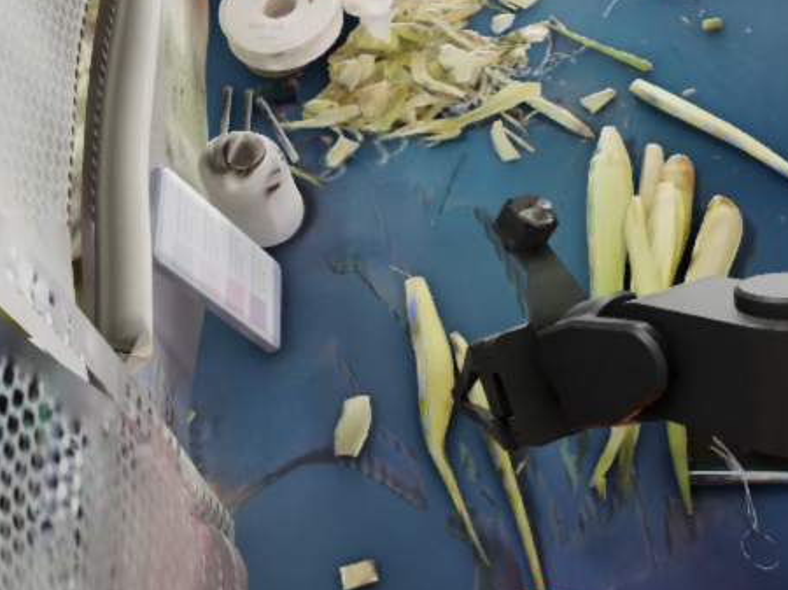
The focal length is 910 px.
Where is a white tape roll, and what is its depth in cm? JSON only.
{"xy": [305, 0], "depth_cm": 82.5}
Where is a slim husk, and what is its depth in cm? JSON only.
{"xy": [531, 554], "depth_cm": 59.4}
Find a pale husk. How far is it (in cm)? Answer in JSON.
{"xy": [661, 98], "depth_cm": 75.0}
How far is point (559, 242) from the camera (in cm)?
71.4
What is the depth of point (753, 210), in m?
0.698
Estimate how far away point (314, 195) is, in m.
0.781
